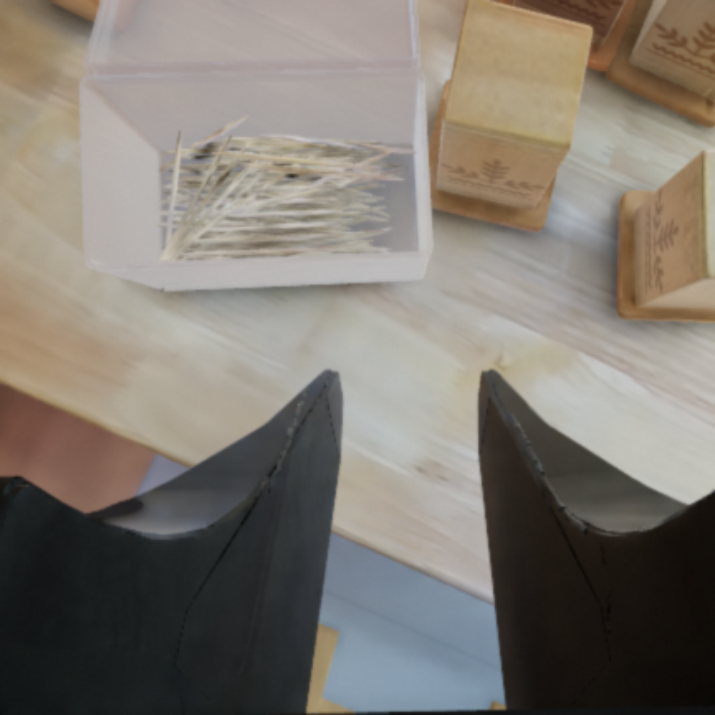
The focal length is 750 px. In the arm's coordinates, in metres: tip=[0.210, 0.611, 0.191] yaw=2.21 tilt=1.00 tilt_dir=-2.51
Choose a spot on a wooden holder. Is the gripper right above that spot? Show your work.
Wooden holder: pixel (705, 115)
Spot straight below the gripper: (412, 382)
Gap right in the picture ≈ 0.126 m
Gap up in the picture ≈ 0.117 m
Picture right, in the arm's axes = (cos(yaw), sin(yaw)) = (cos(2.21), sin(2.21)) = (-0.597, 0.803)
Picture up, in the arm's axes = (-sin(yaw), cos(yaw)) = (-0.803, -0.597)
Move = gap right · picture right + gap up · picture up = 0.126 · (-0.597, 0.803) + 0.117 · (-0.803, -0.597) = (-0.169, 0.031) m
Target = tip + move = (0.210, 0.611) + (-0.169, 0.031) = (0.041, 0.642) m
Length of the move = √((-0.169)² + 0.031²) = 0.172 m
Lined up (within 0.02 m)? 0.172 ≥ 0.02, so no
